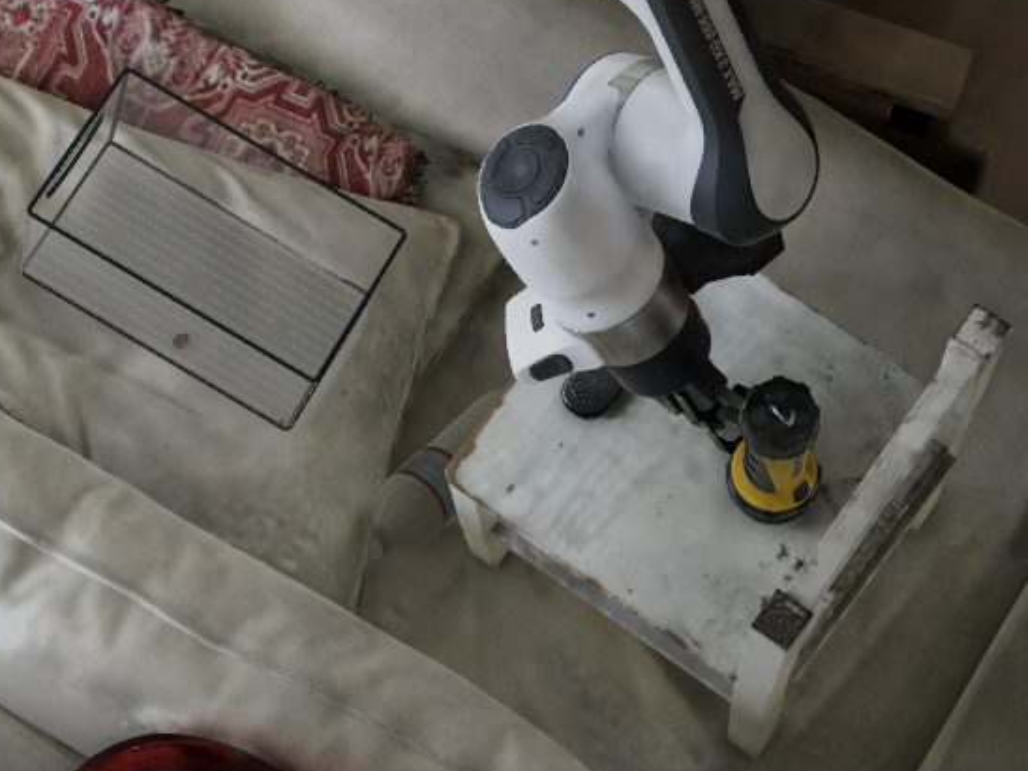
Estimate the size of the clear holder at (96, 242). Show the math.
Real size ≈ 27.2 cm
Edges: (59, 161), (349, 333)
Apparent size = √((349 − 59)² + (333 − 161)²) = 337 px
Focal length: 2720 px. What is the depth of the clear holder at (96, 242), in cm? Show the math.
Distance = focal length × real size ÷ apparent size = 2720 × 27.2 ÷ 337 = 219.5 cm
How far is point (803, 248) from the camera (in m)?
2.303
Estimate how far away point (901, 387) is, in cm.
201.4
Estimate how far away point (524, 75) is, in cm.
236.4
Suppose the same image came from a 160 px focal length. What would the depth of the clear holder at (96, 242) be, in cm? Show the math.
Distance = focal length × real size ÷ apparent size = 160 × 27.2 ÷ 337 = 12.9 cm
